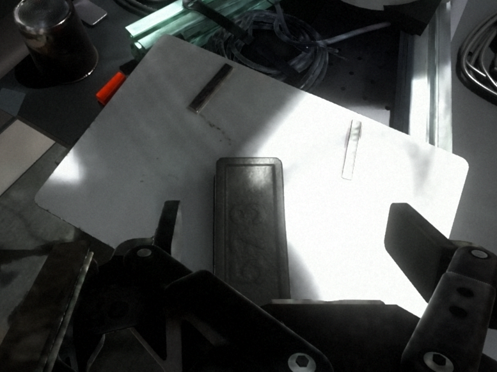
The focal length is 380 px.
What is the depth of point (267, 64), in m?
0.423
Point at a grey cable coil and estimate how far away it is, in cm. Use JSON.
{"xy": [320, 62], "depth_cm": 40.1}
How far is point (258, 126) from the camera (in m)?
0.328
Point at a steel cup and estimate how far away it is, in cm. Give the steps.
Position in the image: (54, 45)
Edge pixels: (28, 50), (82, 23)
Size in pixels = √((82 − 28)² + (50 − 23)²) = 60 px
Physical size ≈ 6.0 cm
Distance from the camera = focal length × physical size / size in pixels = 380 × 6.0 / 60 = 38.0 cm
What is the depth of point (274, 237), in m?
0.259
